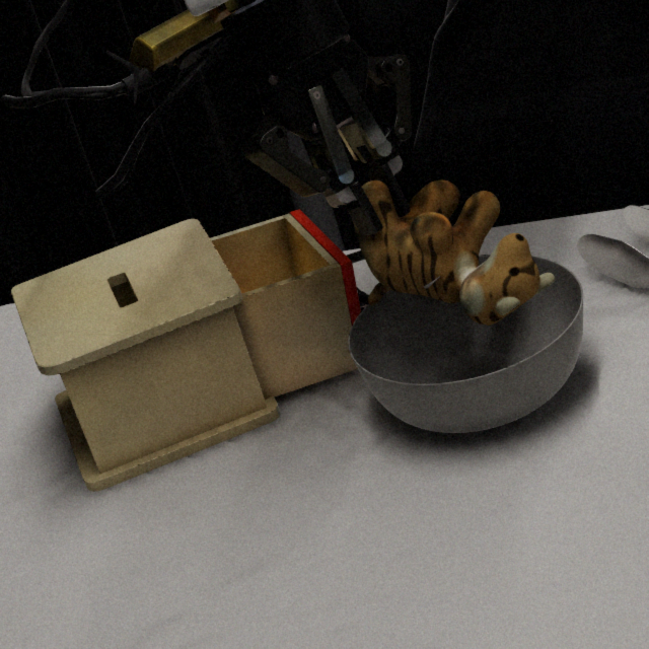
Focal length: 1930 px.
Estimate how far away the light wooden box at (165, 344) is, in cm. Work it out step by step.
Real span ≈ 22.9 cm
Edge pixels: (64, 385), (353, 269)
Span in pixels = √((353 − 64)² + (385 − 269)²) = 311 px
Distance = focal length × real span ÷ span in pixels = 1930 × 22.9 ÷ 311 = 142.1 cm
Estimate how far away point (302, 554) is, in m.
1.286
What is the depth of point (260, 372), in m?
1.438
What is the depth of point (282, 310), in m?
1.424
